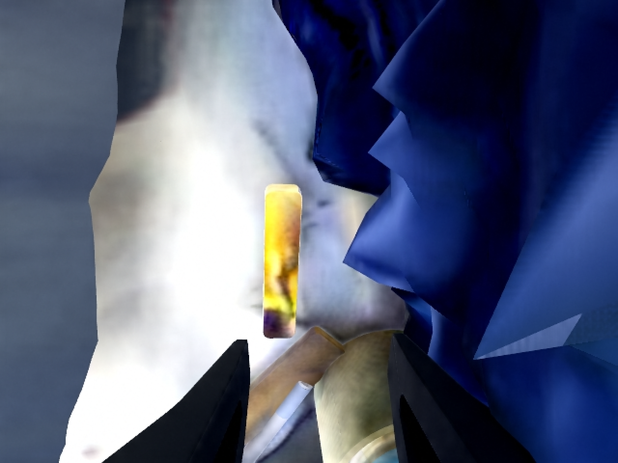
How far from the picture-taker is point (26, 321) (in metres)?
0.132

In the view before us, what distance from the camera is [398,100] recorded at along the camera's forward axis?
0.086 metres

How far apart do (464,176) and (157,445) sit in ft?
0.258

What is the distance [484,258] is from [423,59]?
4.2cm

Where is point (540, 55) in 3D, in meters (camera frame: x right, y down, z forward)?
(0.034, -0.026, 0.064)

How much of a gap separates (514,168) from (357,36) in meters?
0.125

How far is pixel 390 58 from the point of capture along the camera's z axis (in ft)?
0.580

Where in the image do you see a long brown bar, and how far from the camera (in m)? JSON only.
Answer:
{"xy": [314, 366], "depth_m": 0.258}

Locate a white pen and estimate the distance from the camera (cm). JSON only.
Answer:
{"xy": [295, 394], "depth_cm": 26.2}

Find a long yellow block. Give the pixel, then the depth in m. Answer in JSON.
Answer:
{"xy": [285, 269], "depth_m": 0.225}

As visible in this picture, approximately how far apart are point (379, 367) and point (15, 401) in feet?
0.533

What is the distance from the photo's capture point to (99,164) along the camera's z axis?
0.129 metres

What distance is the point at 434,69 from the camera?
0.272 ft

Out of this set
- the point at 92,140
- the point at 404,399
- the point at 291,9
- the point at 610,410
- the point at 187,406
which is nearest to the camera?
the point at 610,410

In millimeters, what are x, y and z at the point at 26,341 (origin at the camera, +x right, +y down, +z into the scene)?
(-87, 34, 134)

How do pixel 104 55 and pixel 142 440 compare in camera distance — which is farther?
pixel 104 55

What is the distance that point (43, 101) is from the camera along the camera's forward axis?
11.1 centimetres

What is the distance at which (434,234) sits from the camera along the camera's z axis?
0.351 feet

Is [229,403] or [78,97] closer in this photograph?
[229,403]

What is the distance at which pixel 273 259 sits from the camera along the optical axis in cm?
22.2
